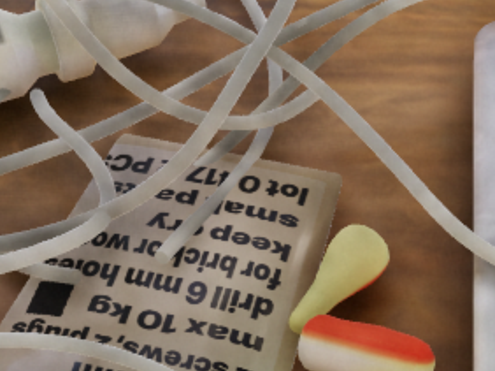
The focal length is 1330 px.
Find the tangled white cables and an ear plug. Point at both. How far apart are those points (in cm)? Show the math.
Tangled white cables: pixel (44, 243), depth: about 23.5 cm
Ear plug: pixel (330, 285), depth: about 25.1 cm
Gap in the image plane: about 5.0 cm
Depth gap = 25.1 - 23.5 = 1.6 cm
Distance = sqrt(gap in the image plane^2 + depth gap^2) = sqrt(5.0^2 + 1.6^2) = 5.2 cm
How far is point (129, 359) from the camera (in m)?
0.195
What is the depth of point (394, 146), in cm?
28.9
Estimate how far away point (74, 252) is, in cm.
26.2
